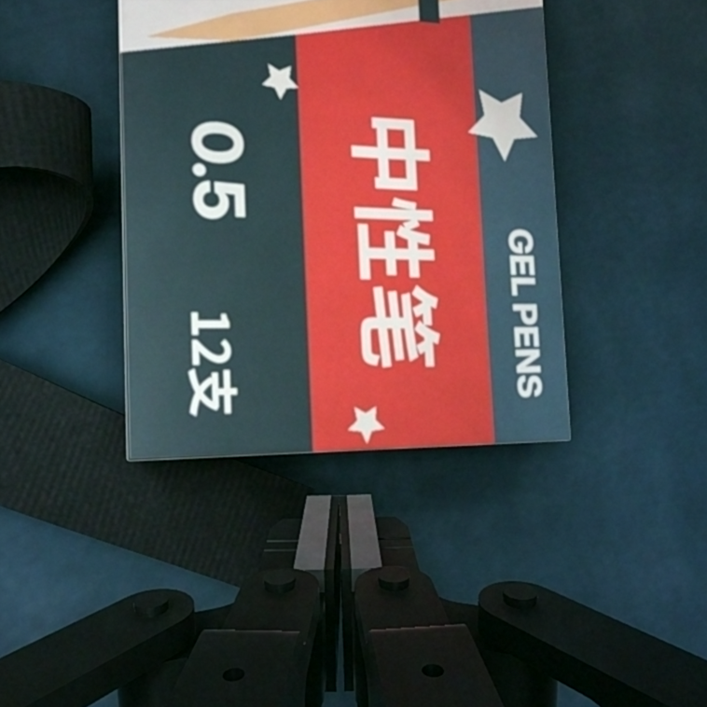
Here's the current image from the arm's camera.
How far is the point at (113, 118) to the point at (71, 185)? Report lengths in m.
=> About 0.022 m
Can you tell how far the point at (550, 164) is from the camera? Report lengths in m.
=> About 0.169 m
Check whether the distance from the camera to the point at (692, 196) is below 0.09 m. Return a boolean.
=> False
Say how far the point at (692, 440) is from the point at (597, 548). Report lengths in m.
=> About 0.039 m
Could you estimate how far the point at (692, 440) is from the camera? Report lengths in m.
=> About 0.189 m
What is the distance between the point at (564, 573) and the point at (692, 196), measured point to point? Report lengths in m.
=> About 0.106 m
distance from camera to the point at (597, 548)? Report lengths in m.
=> About 0.182 m
